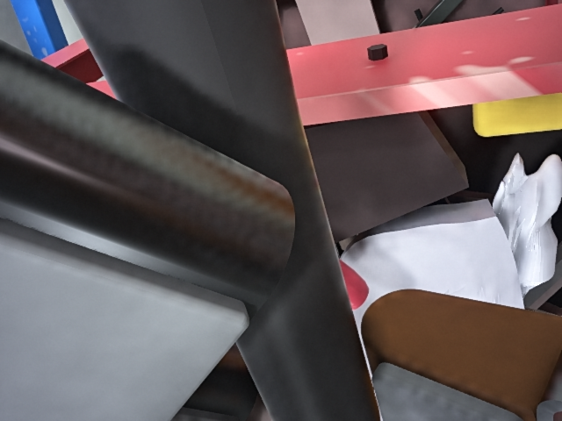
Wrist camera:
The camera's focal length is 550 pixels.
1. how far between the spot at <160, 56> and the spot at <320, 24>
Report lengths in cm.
38.3 centimeters
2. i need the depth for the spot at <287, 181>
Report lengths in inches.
2.7 inches
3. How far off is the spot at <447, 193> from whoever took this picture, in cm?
19.2 centimeters
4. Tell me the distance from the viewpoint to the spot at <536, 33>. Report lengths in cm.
18.3 centimeters
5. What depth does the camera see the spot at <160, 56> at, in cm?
5.8 centimeters
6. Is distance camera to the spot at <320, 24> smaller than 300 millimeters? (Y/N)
N
